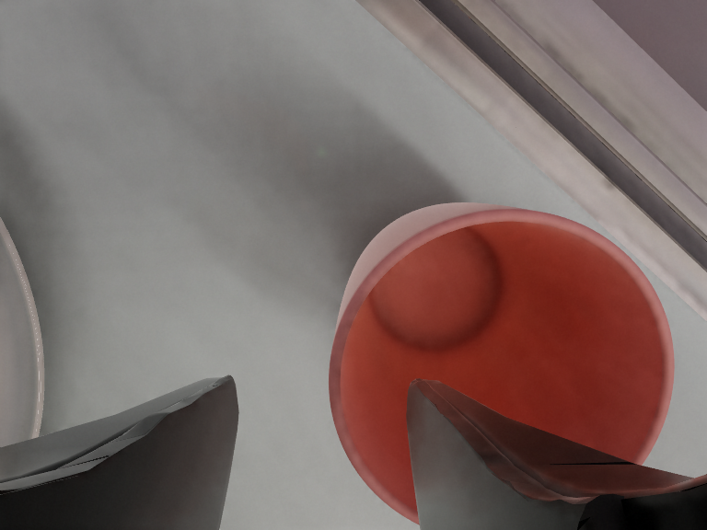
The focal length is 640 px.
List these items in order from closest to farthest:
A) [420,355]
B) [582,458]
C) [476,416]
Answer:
[582,458], [476,416], [420,355]

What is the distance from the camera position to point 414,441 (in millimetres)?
112

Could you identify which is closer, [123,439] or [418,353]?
[123,439]

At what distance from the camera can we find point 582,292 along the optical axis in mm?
180

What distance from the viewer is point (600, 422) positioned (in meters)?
0.165

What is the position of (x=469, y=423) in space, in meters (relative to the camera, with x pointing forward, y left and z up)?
(0.076, -0.014, -0.019)

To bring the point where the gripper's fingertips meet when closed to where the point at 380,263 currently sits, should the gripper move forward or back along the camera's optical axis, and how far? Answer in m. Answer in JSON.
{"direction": "forward", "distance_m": 0.020}

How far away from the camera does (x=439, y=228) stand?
136 mm

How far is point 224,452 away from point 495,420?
54 millimetres

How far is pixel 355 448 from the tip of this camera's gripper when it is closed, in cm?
3.7

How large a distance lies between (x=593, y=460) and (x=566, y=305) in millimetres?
141

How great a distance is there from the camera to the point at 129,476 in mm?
66

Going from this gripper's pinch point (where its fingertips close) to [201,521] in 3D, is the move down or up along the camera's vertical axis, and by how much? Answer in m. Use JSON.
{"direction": "down", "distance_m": 0.019}

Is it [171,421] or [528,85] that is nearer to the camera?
[171,421]

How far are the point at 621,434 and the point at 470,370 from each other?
0.253 ft

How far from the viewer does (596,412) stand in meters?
0.168

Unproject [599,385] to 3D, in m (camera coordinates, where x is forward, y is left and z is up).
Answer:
(0.172, -0.066, -0.032)

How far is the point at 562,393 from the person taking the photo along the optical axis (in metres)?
0.186

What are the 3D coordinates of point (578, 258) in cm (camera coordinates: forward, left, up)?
(16.6, -5.8, 0.2)

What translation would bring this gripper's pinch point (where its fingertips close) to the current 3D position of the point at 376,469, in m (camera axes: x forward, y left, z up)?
(0.034, -0.011, -0.029)

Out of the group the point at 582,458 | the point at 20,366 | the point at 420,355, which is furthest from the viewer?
the point at 420,355

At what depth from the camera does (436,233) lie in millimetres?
136

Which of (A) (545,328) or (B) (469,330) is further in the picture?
(B) (469,330)

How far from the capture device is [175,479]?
0.083 metres

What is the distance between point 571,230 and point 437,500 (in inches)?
2.82

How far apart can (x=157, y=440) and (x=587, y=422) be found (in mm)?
129

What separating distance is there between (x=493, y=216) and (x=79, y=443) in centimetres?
9.5
